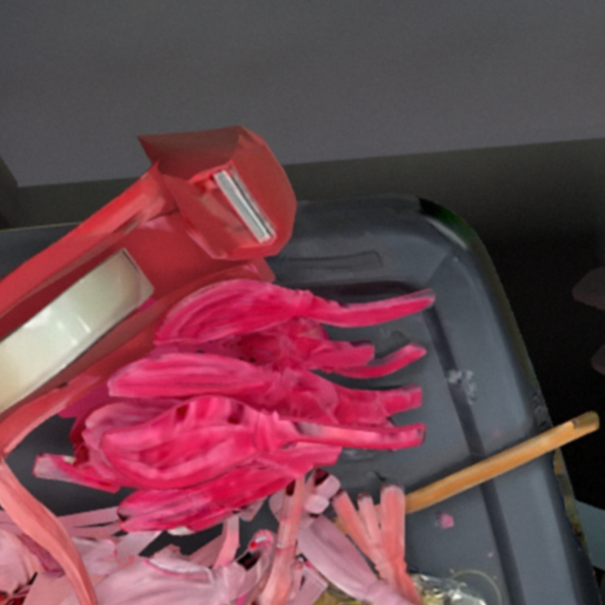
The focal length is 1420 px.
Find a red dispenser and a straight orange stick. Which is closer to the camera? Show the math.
Red dispenser: at (122, 289), depth: about 56.4 cm
Straight orange stick: at (485, 472), depth: about 64.6 cm
Depths: 56.4 < 64.6
Closer to the camera: red dispenser
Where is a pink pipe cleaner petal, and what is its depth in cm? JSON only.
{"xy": [168, 458], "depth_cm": 54.0}
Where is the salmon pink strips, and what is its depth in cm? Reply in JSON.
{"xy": [384, 551], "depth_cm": 63.7}
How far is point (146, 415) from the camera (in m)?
0.552
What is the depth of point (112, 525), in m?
0.634
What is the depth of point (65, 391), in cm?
56.5
